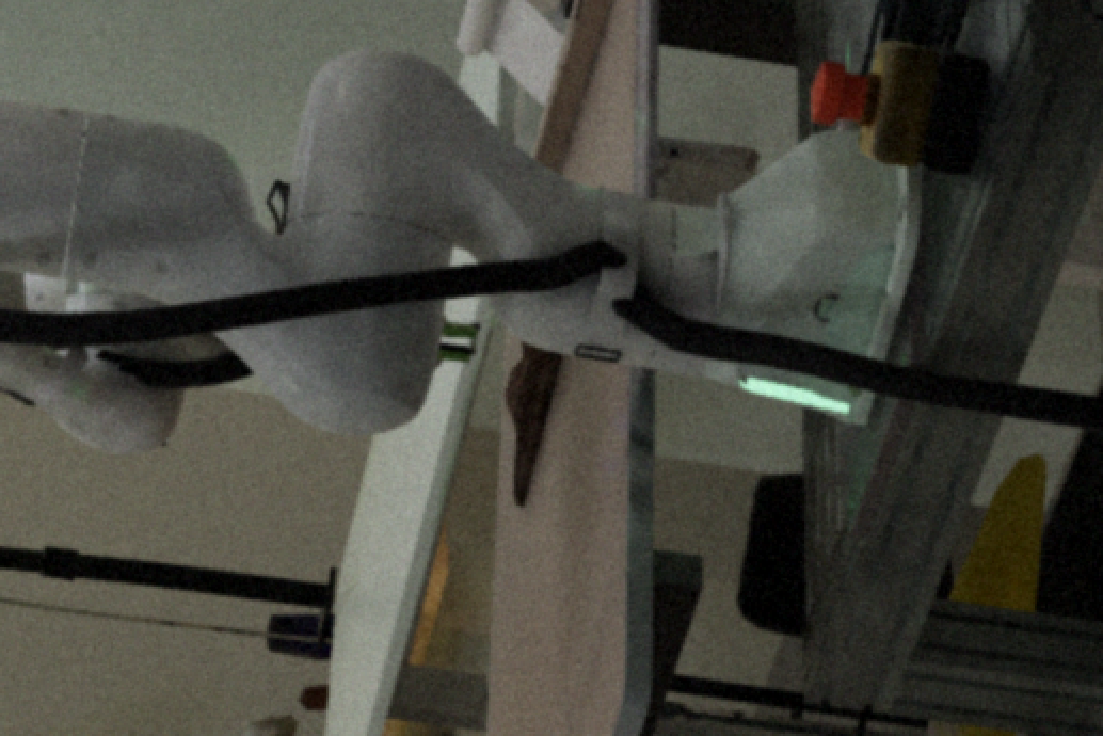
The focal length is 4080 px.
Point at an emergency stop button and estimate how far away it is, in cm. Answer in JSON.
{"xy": [897, 118], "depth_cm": 251.0}
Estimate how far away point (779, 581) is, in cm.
495.1
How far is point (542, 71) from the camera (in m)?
3.571
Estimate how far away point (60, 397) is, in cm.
297.4
